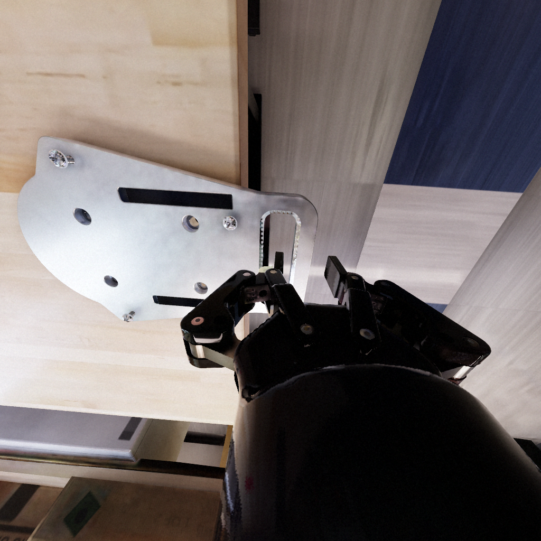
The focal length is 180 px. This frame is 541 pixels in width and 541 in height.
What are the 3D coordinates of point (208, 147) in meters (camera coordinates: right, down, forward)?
(-0.052, -0.103, 0.151)

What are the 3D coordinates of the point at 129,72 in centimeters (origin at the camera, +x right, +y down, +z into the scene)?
(-10.2, -14.4, 13.2)

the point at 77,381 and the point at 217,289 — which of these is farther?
the point at 77,381

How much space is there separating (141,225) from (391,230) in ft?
3.396

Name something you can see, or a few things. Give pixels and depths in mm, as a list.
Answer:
- silver metal platform [104,221]: 165 mm

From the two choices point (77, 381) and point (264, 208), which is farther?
point (77, 381)

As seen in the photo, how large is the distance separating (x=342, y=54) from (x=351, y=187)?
0.432m

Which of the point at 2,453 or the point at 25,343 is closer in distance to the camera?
the point at 25,343

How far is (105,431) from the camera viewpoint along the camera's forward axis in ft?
2.533

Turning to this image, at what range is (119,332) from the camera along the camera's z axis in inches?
10.54

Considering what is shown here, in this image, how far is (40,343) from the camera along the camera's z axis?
0.290 metres

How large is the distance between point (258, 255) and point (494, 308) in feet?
5.395

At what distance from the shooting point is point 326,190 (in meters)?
0.828

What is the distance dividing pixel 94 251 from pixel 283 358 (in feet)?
0.713

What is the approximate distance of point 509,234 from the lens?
0.875 meters

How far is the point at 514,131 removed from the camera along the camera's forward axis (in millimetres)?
694

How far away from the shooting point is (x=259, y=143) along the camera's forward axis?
728 millimetres

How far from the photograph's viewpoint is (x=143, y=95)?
13.8 cm
